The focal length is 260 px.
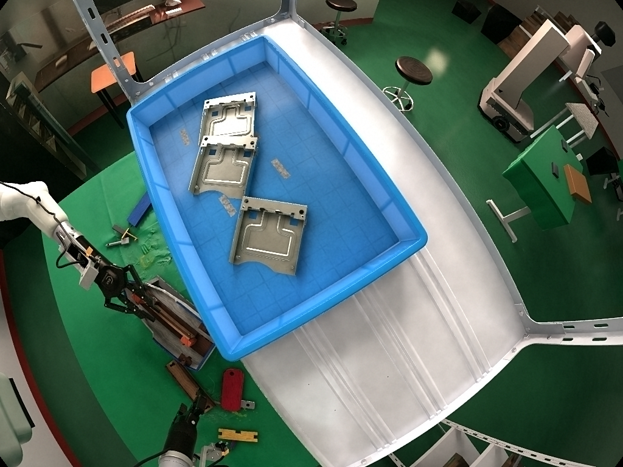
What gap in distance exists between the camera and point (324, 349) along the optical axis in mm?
417

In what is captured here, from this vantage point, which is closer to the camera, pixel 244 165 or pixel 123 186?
pixel 244 165

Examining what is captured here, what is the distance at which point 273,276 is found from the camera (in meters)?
0.44

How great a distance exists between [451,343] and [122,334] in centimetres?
85.4

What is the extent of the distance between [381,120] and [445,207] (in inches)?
8.66

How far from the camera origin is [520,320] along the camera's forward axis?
1.364 ft

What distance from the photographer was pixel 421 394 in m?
0.40

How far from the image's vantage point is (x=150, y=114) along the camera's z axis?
0.48 m

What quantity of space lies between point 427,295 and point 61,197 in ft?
7.37

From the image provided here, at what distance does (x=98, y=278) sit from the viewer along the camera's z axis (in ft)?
1.43

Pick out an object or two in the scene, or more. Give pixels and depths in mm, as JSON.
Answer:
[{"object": "blue plastic bin", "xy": [342, 236], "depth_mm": 447}, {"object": "red rounded board", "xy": [235, 393], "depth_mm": 608}]

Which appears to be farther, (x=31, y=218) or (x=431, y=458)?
(x=431, y=458)

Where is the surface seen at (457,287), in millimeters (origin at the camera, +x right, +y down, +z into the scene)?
(272, 102, 435)

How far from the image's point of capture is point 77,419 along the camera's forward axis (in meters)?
0.96

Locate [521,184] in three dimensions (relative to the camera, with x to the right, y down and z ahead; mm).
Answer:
(1264, -294, 1218)

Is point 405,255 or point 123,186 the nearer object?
point 405,255

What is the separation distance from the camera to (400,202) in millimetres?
390

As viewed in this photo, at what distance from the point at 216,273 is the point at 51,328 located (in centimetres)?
184.6
